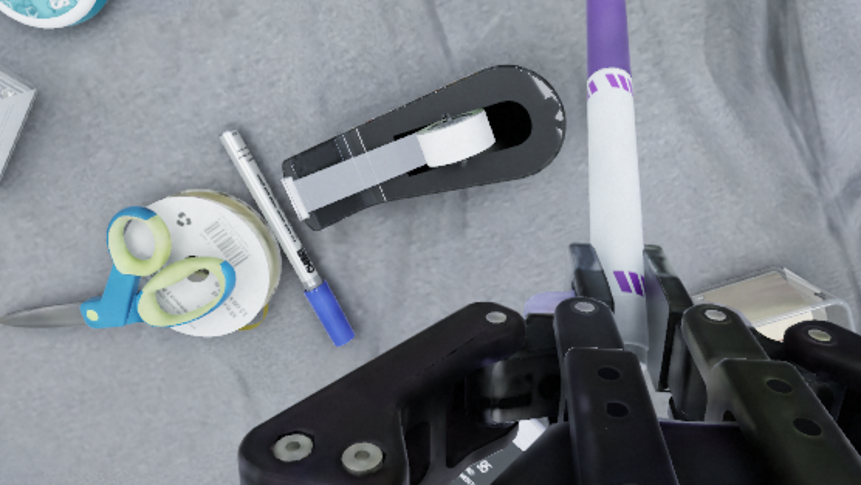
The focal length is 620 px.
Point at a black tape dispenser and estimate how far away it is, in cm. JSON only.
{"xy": [517, 116], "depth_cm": 37.9}
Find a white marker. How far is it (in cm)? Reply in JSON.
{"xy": [618, 194], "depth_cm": 16.7}
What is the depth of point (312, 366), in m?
0.454
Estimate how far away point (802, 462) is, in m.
0.079
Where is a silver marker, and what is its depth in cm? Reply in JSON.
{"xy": [243, 160], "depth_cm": 39.6}
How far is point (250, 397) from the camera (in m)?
0.461
